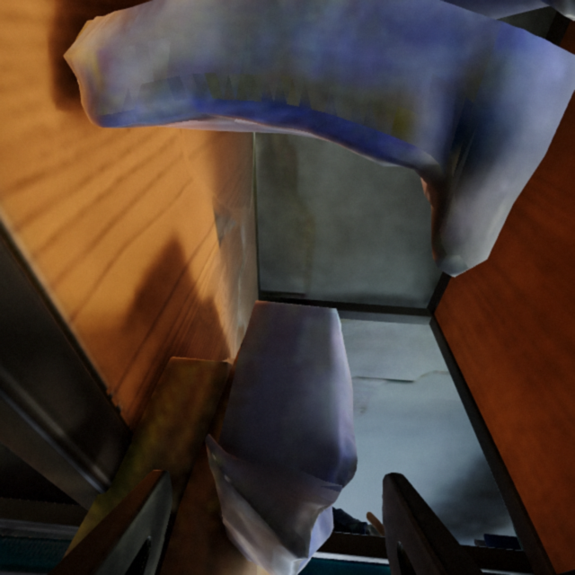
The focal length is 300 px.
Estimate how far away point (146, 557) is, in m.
0.07
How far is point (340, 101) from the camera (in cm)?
4.9
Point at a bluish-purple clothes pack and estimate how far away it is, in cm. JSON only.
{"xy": [280, 465], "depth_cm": 7.8}
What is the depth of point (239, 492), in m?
0.07
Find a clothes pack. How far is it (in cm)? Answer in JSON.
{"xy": [471, 120], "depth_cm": 4.4}
